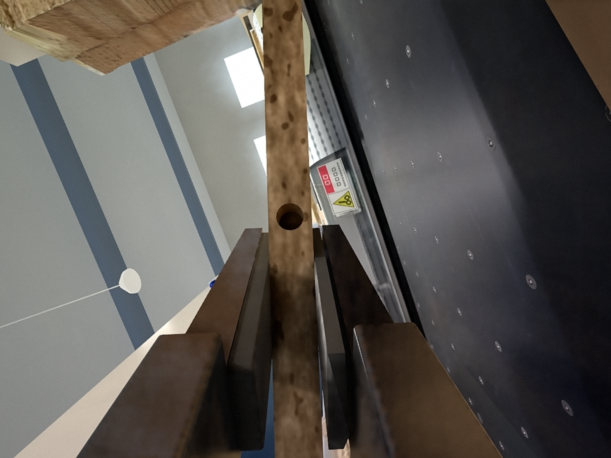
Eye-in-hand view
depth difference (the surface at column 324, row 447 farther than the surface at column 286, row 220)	47.7 cm
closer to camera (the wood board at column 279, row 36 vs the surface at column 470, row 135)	The wood board at column 279, row 36
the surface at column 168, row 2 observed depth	44.8 cm
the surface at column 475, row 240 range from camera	23.9 cm
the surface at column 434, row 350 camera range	57.7 cm
